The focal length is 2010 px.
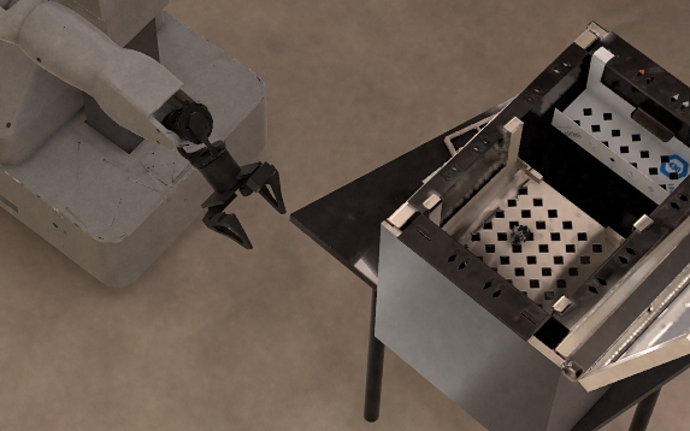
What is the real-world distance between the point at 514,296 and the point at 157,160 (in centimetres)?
129.2

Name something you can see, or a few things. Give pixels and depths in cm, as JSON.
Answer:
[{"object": "large perforated metal tray", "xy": [611, 240], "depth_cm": 309.9}, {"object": "white perforated metal panel", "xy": [682, 157], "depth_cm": 313.3}]

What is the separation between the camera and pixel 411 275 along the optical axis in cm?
303.1

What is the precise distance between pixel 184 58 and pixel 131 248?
432 millimetres

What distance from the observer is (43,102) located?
3959mm

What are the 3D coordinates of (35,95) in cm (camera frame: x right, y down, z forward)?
(-60.6, -23.4, 393.6)

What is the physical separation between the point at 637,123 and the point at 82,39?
0.896 m

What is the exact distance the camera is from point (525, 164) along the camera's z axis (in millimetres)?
3148

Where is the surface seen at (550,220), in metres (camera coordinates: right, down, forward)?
(0.318, 0.008, 3.114)

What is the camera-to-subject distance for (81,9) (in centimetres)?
362.9

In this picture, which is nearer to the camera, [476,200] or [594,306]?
[594,306]

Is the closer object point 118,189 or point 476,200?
point 476,200

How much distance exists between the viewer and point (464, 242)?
10.149ft

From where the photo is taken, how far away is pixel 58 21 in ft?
10.680

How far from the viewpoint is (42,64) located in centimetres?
327.6

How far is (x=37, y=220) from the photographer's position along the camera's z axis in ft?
13.425

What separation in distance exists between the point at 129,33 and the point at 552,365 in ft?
3.925

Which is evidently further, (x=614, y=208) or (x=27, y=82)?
(x=27, y=82)
